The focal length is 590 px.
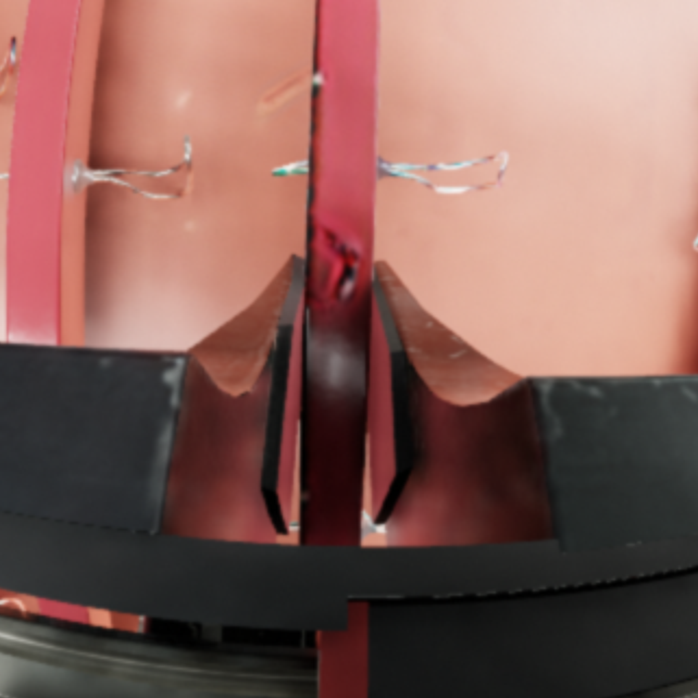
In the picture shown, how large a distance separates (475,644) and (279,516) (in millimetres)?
75

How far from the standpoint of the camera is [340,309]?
4.99 inches

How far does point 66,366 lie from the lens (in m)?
0.036

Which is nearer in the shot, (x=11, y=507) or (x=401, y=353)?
(x=11, y=507)

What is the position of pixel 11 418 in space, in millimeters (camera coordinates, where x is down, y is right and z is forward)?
(5, -22, 34)

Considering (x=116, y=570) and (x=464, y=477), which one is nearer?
(x=116, y=570)

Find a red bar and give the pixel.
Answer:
[53,57]

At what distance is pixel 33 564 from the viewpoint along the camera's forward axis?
0.030 meters

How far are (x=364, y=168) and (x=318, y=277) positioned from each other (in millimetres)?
25

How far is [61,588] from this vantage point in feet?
0.099

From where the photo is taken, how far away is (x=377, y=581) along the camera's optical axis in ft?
0.104

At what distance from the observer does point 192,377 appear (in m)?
0.038

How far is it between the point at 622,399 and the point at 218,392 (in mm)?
31

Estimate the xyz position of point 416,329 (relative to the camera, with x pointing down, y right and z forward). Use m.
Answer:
(-0.003, 0.012, 0.101)

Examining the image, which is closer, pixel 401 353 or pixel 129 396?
pixel 129 396

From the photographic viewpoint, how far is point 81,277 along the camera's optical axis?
166 millimetres

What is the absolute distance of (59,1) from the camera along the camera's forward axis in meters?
0.118

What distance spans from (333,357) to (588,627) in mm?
99
